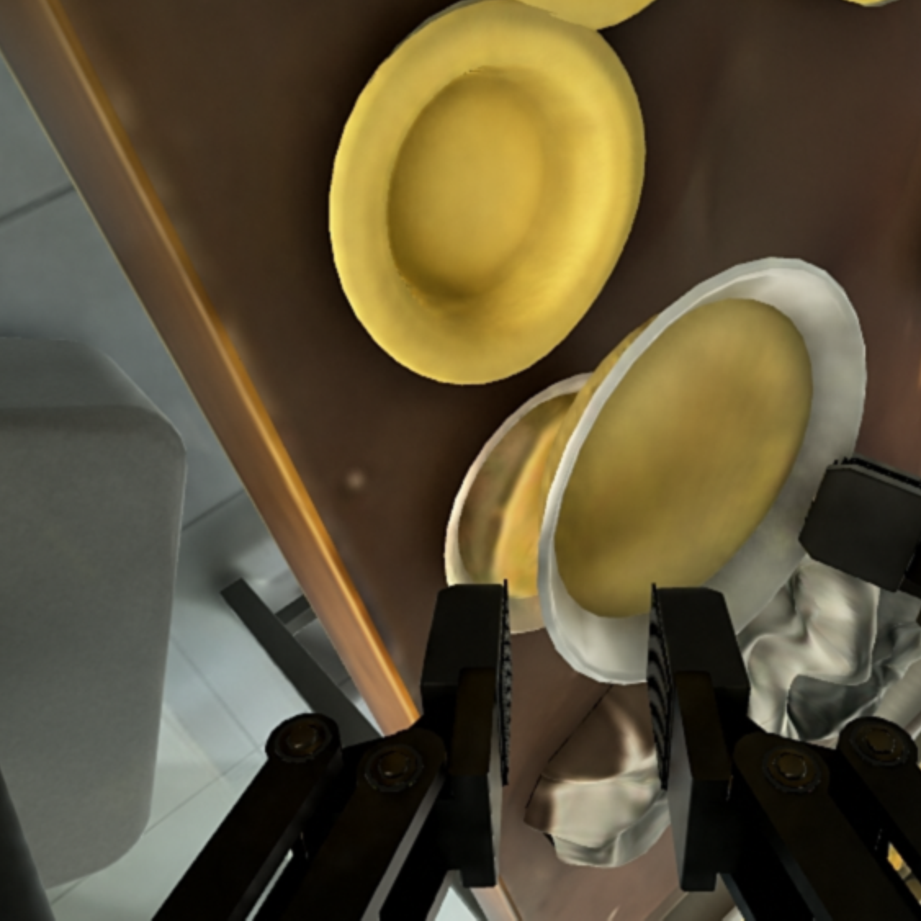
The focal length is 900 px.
Q: What's the hand-relative offset to the yellow oval dish at pixel (499, 257)?
A: left by 0.6 inches, up by 0.5 inches, forward by 4.1 inches
Q: What's the hand-relative offset to point (543, 128)?
A: left by 0.2 inches, up by 1.5 inches, forward by 4.4 inches
Q: How far left or right of the fingertips is point (434, 483)?
A: left by 1.2 inches
Q: Estimate the camera's range to point (434, 483).
A: 8.6 inches
